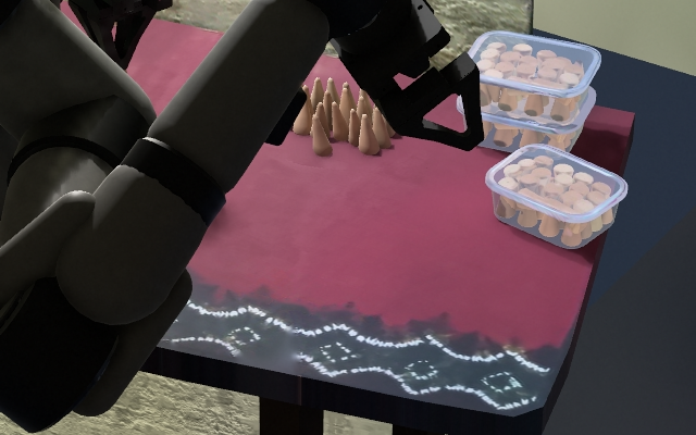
The filled clear container at (560, 113) is at a depth of 8.4 feet.
Along the camera's viewing axis, the surface at (104, 5) is 8.0 feet out.
With the surface at (265, 87) set to zero depth, the surface at (551, 90) sits at 2.9 feet.
Of the standing tan incense cone at (352, 139) and the surface at (37, 350), the more distant from the viewpoint is the standing tan incense cone at (352, 139).
The surface at (500, 117) is farther from the camera than the surface at (235, 158) by 3.0 feet.
The camera sees the surface at (100, 0) at a depth of 8.0 feet.
Straight-line distance, the surface at (265, 87) to the filled clear container at (560, 113): 3.0 feet.
